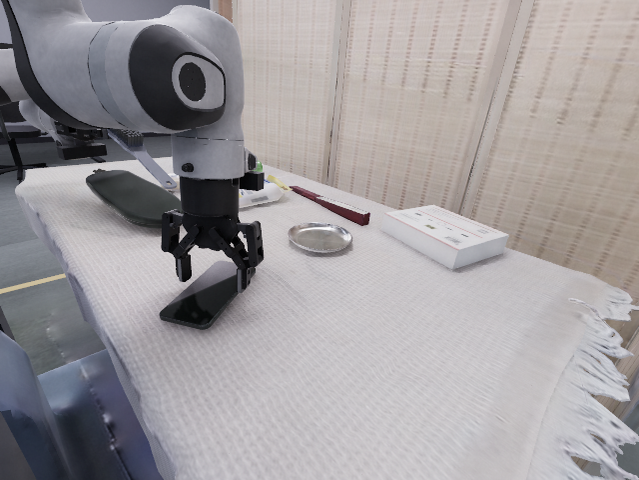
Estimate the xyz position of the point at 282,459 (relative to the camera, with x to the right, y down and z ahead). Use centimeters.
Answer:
(-3.3, 19.2, 27.9)

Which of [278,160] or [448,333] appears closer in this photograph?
[448,333]

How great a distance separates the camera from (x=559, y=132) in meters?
0.79

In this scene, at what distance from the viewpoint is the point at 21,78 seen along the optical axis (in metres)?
0.30

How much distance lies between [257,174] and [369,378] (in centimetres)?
30.9

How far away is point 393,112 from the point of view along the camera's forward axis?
1.00 meters

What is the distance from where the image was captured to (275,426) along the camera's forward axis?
30.6 cm

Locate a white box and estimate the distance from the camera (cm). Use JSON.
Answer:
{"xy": [449, 234], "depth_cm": 65.1}

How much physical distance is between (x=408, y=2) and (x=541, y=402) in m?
0.99

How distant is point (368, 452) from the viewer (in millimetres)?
290

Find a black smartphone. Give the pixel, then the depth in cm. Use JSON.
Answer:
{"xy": [217, 292], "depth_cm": 47.5}

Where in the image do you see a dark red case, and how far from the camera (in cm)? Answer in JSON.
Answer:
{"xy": [354, 212], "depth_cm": 78.3}

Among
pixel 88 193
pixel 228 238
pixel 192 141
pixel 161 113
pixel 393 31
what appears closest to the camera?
pixel 161 113

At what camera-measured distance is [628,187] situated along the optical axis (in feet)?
2.45

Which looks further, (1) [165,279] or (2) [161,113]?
(1) [165,279]

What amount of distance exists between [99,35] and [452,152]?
0.88 metres

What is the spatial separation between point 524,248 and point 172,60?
969 millimetres

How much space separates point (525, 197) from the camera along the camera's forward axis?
0.87m

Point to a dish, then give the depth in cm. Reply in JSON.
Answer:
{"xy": [327, 241], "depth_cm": 67.7}

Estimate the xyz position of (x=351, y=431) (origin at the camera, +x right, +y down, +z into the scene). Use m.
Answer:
(0.031, 0.184, 0.307)

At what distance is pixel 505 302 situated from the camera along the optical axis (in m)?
0.52
